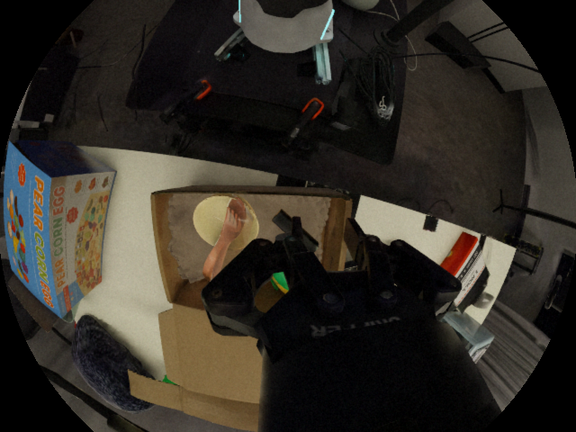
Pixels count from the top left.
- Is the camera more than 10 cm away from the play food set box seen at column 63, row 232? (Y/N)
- Y
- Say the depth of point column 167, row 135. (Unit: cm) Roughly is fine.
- 94 cm
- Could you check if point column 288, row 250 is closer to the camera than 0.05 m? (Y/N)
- N
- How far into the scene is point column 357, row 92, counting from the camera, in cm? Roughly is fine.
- 35 cm
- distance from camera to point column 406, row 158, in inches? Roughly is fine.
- 45 in
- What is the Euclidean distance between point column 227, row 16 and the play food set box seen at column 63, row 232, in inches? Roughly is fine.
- 20 in
